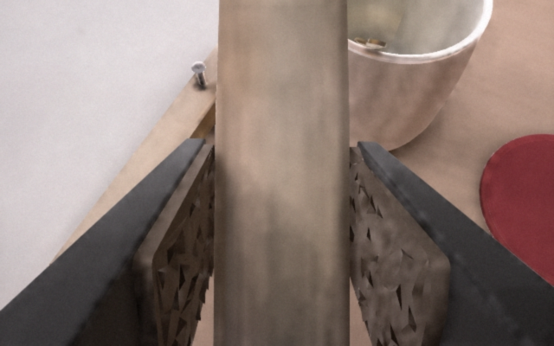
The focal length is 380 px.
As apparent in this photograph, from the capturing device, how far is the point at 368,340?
7.03 inches

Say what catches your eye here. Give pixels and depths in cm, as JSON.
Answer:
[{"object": "gold teaspoon", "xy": [378, 44], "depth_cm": 13.8}]

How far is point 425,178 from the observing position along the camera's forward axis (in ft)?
0.696

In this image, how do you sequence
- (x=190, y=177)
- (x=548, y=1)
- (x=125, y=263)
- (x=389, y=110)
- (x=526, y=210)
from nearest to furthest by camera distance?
(x=125, y=263)
(x=190, y=177)
(x=389, y=110)
(x=526, y=210)
(x=548, y=1)

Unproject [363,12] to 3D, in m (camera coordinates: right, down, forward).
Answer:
(0.051, -0.095, 0.226)

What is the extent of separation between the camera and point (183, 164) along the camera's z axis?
0.064 metres

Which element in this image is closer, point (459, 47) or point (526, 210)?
point (459, 47)

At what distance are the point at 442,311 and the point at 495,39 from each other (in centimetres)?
26.9

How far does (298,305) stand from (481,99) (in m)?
0.215

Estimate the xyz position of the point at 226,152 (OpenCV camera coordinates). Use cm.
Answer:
(-1.0, -0.4, 7.5)

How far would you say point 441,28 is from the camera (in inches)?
7.97

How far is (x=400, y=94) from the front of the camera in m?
0.164

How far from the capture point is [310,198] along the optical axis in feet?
0.239

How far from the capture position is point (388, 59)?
0.483ft

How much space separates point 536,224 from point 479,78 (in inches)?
3.78

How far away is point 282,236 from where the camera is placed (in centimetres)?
7.2
